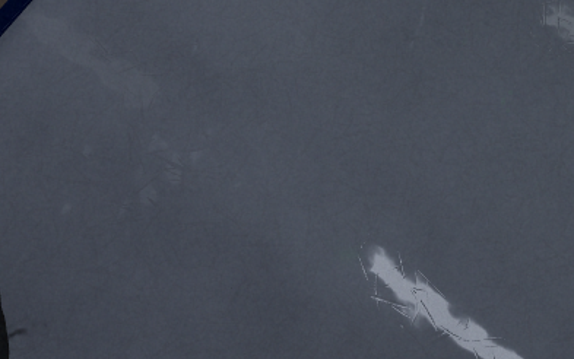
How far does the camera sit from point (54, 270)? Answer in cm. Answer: Around 21.4 centimeters.
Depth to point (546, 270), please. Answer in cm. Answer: It's about 23.3 centimeters away.
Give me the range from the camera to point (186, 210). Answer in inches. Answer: 8.8 inches, roughly.
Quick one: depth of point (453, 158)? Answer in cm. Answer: Around 24.1 centimeters.
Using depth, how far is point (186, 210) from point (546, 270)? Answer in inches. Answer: roughly 3.7 inches
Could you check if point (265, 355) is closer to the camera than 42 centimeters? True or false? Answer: true
